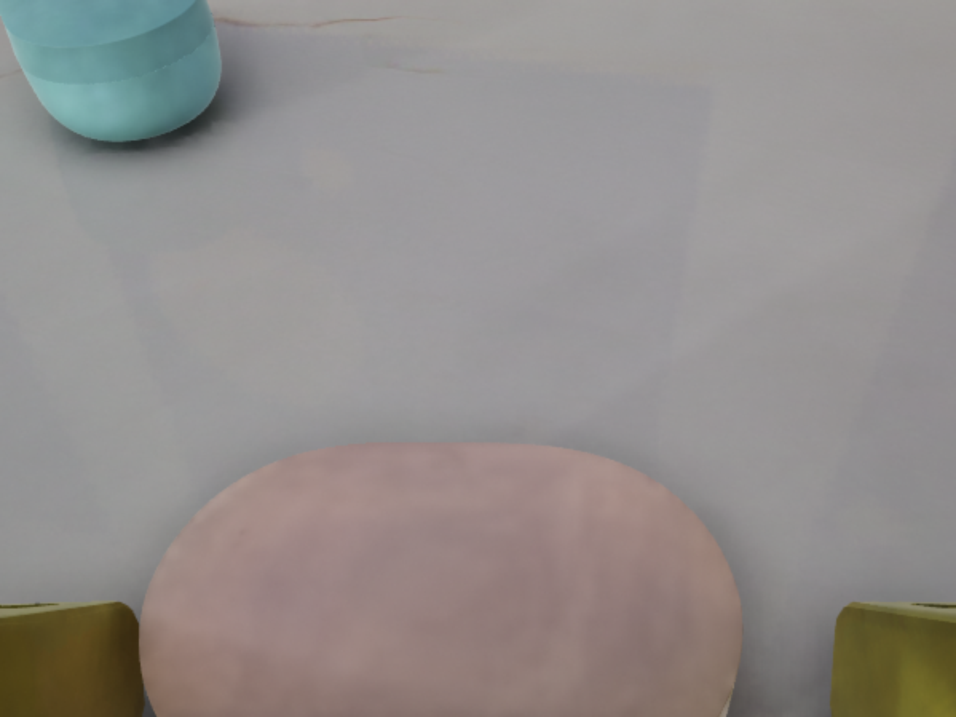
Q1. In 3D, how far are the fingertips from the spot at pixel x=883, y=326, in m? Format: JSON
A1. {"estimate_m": 0.099}

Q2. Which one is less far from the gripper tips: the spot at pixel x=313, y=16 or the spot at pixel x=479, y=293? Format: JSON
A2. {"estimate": "spot at pixel x=479, y=293"}

